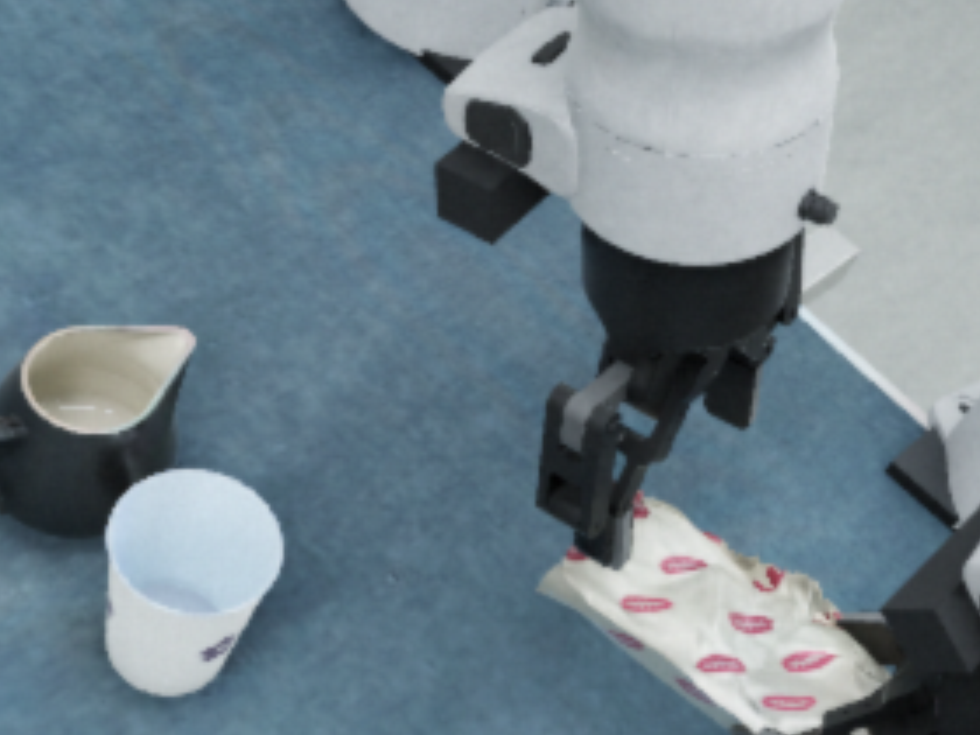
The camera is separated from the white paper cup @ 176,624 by seventy centimetres.
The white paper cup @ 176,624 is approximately seven centimetres in width.
